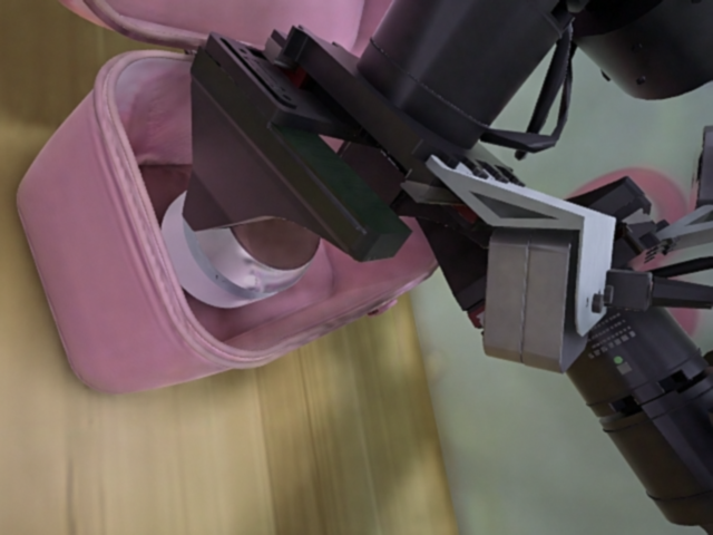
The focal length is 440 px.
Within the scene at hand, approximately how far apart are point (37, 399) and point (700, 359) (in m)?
0.288

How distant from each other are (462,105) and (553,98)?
0.039 m

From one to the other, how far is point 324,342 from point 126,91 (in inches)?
8.01

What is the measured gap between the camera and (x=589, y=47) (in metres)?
0.176

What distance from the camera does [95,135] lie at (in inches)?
5.69

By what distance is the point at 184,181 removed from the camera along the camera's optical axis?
10.33 inches

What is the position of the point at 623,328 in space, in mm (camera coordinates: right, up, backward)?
(122, -28, -200)

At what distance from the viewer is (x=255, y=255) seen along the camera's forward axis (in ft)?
0.698

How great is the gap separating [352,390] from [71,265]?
210mm

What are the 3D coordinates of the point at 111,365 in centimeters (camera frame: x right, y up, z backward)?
(-9.6, -3.8, -17.2)

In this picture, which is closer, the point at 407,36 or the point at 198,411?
the point at 407,36

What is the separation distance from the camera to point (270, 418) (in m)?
0.267

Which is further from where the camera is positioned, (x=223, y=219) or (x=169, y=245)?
(x=169, y=245)

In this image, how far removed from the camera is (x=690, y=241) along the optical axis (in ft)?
0.716

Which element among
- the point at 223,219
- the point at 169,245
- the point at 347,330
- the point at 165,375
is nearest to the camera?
the point at 165,375

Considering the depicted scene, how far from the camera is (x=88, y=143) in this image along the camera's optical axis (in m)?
0.148

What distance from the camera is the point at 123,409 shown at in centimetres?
20.8

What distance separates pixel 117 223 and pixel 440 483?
13.32 inches

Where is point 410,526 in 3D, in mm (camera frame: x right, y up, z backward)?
(41, -196, -333)

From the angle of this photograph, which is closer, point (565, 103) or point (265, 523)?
point (565, 103)

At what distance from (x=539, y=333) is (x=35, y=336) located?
202mm

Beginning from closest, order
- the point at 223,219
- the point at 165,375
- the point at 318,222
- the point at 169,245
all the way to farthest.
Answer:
the point at 318,222 < the point at 165,375 < the point at 223,219 < the point at 169,245

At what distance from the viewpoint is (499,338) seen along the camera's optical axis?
132mm
